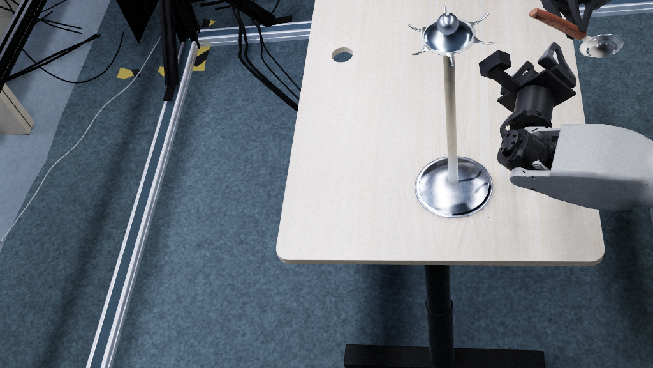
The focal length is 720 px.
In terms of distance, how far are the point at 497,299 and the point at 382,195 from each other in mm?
681

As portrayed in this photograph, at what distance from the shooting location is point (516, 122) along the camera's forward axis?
1087 mm

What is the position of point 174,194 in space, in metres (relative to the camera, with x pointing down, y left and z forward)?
(0.034, 0.488, 2.308)

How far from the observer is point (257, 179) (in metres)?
2.292

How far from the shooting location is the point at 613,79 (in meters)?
2.317

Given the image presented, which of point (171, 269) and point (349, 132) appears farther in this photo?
point (171, 269)

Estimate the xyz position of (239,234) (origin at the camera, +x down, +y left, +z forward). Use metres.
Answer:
(0.153, 0.263, 2.176)

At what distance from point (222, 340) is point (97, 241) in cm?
56.4

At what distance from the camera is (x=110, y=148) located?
247.3cm

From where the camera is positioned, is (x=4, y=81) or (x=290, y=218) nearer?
(x=290, y=218)

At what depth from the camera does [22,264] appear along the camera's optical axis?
2.234 metres

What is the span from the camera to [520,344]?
6.038 feet

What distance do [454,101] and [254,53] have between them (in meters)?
1.566

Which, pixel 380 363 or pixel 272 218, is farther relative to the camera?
pixel 272 218

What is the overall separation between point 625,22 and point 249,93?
1315 millimetres

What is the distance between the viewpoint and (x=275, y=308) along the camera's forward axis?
2.008 m

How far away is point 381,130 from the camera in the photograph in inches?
59.51
